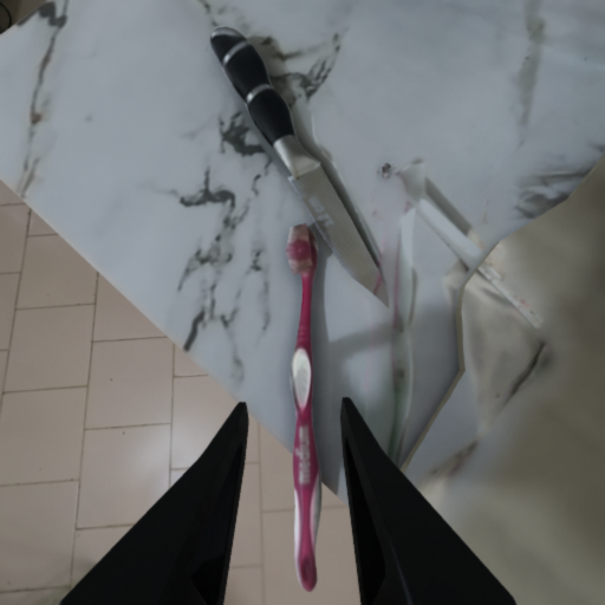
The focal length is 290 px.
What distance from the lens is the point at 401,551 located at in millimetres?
62

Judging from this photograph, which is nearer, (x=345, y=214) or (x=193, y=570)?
(x=193, y=570)

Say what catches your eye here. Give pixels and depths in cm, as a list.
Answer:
- kitchen knife (235, 51): 19.0 cm
- pink toothbrush (305, 527): 13.9 cm

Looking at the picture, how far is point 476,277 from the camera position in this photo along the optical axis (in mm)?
170

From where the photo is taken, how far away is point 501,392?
156 millimetres

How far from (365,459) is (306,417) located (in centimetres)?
6.5

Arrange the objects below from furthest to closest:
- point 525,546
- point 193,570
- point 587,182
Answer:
1. point 587,182
2. point 525,546
3. point 193,570

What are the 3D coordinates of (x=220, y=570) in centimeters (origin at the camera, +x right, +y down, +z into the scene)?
(-2.7, 8.8, 9.6)

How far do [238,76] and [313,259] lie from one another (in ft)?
0.430

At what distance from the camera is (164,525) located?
70 millimetres

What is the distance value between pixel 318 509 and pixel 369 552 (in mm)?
51

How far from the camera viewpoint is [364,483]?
86mm

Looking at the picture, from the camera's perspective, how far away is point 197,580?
95 mm

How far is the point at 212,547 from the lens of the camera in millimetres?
99

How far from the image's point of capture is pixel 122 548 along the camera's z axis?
0.065 metres

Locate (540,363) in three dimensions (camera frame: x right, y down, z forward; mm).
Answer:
(129, 33, 158)

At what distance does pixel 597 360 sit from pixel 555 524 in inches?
3.38

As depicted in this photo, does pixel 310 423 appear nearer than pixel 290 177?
Yes
